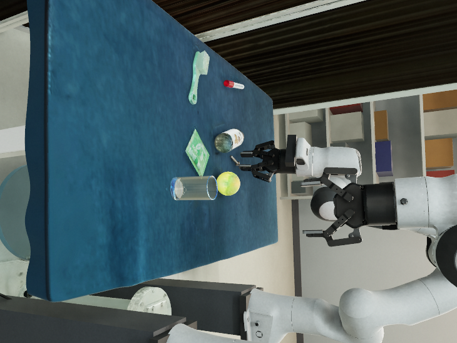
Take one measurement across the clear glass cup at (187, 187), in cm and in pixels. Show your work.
Physical size ≈ 11.1 cm
Edges: (169, 188), (217, 187)
Size in the image = √((217 − 169)² + (188 − 187)²) = 48 px
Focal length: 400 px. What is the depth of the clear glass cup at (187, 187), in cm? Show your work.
Depth = focal length × physical size / size in the image = 400 × 11.1 / 48 = 92.5 cm
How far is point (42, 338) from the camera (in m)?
1.00
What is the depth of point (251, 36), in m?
1.53
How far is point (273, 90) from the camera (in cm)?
187.6
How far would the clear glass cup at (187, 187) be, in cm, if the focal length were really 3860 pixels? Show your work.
Depth = focal length × physical size / size in the image = 3860 × 11.1 / 48 = 892.6 cm
